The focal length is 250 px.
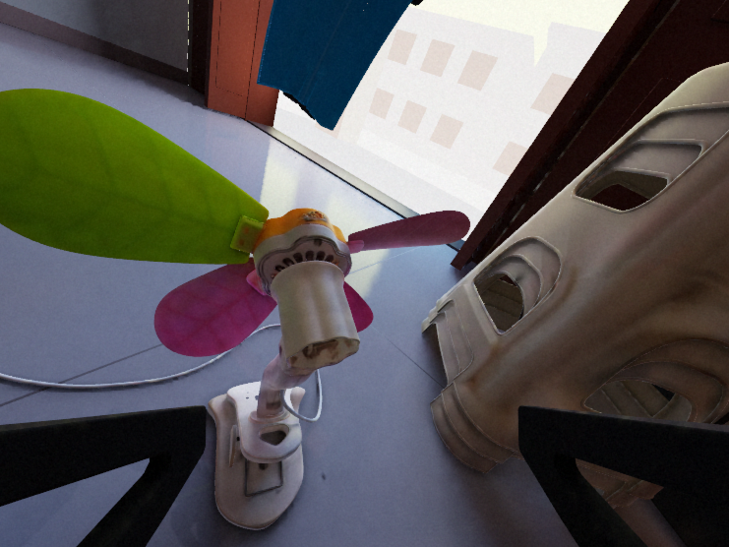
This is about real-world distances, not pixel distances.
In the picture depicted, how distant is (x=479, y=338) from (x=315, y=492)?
0.296 meters

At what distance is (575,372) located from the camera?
0.285 m

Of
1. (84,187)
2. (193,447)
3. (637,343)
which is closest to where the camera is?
(193,447)

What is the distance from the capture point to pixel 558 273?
1.076 ft

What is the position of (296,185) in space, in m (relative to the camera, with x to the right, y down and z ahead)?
(-0.306, -0.392, 1.118)

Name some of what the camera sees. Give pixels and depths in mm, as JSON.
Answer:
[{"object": "colorful toy fan", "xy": [33, 163], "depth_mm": 112}]

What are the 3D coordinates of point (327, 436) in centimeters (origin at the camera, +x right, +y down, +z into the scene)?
(-4.9, 21.4, 32.1)

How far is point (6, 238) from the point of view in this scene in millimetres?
371

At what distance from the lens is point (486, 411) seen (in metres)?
0.331

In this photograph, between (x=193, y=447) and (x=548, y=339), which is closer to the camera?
(x=193, y=447)

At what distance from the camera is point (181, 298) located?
8.66 inches

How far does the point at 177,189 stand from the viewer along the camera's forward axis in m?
0.146

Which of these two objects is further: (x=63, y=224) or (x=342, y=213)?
(x=342, y=213)

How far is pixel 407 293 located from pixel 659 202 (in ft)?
1.648

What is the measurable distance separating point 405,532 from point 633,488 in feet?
1.089

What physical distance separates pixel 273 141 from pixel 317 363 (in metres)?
1.906

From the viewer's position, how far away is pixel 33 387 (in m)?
0.250

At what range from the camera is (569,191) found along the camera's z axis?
0.384 m
